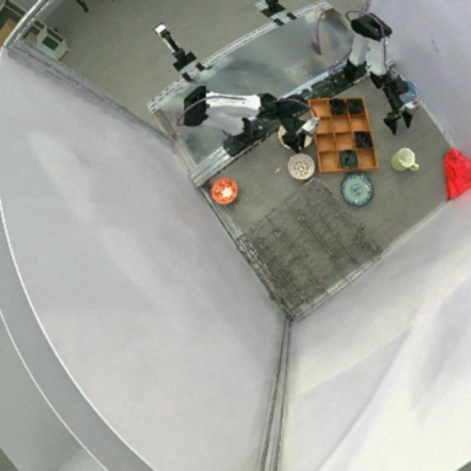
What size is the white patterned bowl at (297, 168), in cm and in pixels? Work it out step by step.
Actual size ≈ 11.6 cm
Edges: (289, 160), (313, 172)
Apparent size = √((313 − 289)² + (172 − 160)²) = 27 px
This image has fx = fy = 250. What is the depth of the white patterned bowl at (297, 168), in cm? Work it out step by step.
Distance = focal length × actual size / apparent size = 250 × 11.6 / 27 = 107.4 cm
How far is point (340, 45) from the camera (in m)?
1.013
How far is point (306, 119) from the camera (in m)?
1.050
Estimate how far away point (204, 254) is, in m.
0.754
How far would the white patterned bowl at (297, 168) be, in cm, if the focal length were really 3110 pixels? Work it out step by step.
Distance = focal length × actual size / apparent size = 3110 × 11.6 / 27 = 1336.1 cm
